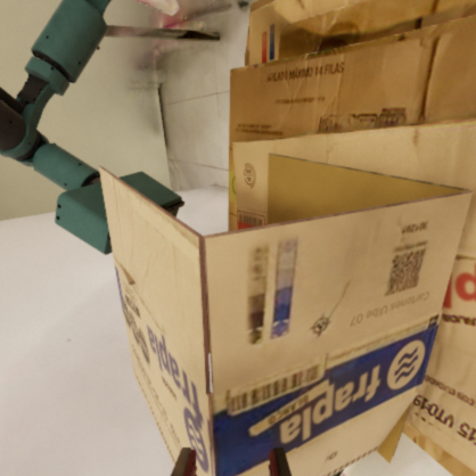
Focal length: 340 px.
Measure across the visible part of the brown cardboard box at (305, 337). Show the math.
Actual size ≈ 28.3 cm
Edge pixels: (130, 351), (437, 328)
Size in the image = √((437 − 130)² + (351 − 328)²) = 308 px
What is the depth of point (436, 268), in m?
0.235
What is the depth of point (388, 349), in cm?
24.6
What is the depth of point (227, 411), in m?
0.193
